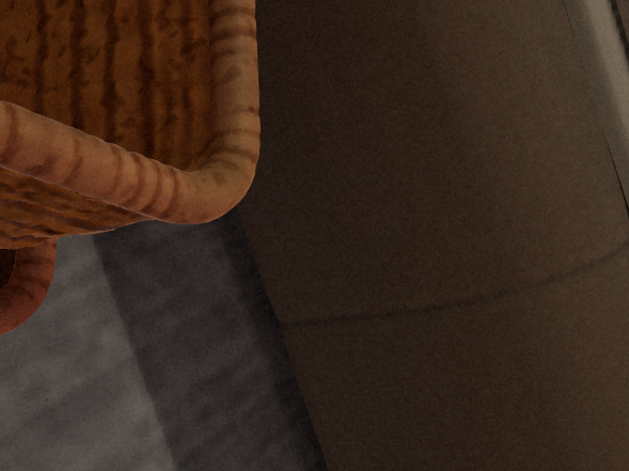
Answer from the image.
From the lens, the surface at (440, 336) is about 452 mm away.
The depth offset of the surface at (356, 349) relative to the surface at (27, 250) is 162 mm.
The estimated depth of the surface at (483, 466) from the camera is 455 mm.
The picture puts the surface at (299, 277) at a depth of 534 mm.
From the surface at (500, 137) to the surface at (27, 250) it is 198 mm.
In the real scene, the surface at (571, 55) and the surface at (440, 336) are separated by 141 mm, point to point.
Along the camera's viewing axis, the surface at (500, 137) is 413 mm out.
